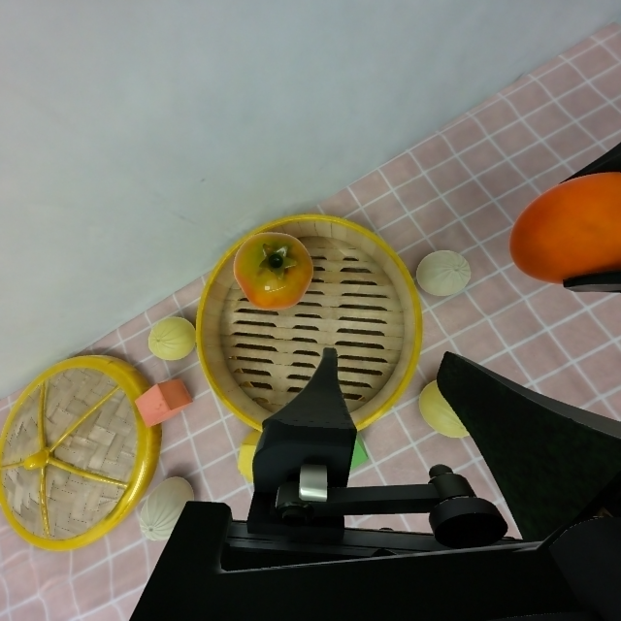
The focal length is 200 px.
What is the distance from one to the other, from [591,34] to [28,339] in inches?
32.07

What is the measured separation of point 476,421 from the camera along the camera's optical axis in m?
0.092

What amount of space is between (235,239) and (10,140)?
166 millimetres

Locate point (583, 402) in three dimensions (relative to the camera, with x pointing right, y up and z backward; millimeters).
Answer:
(279, -94, -206)

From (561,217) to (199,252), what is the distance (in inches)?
12.86

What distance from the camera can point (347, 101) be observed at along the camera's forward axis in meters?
0.184

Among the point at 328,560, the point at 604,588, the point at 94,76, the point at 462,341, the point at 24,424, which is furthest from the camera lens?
the point at 24,424

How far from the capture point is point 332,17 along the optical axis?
0.132 meters

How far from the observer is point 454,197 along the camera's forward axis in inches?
10.23

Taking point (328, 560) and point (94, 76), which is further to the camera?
point (94, 76)

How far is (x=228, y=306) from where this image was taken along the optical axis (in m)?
0.246

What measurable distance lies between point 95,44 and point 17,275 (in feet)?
0.603

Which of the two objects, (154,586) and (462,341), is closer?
(154,586)

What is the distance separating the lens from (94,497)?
229 millimetres

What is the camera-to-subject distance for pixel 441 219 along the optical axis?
0.257 m

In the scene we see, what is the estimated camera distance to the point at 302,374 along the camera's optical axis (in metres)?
0.221

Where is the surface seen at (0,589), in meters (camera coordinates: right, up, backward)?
(-0.382, -0.343, -0.249)
